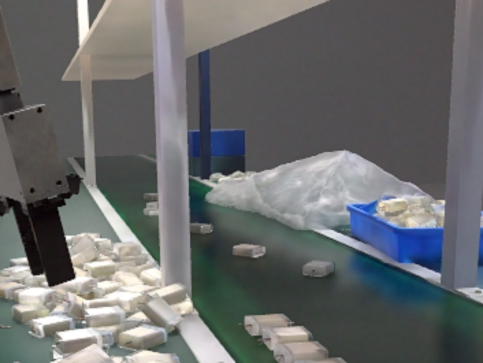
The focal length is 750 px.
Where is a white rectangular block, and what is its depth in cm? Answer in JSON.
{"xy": [43, 325], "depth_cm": 98.1}
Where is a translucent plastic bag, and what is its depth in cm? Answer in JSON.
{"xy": [268, 193], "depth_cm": 211.2}
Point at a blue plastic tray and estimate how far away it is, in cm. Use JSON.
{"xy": [370, 228], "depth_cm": 153.4}
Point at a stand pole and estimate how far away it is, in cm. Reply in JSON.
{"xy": [166, 58], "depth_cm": 102.5}
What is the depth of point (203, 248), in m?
1.60
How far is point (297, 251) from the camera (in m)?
1.53
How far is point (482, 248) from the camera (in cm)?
135.2
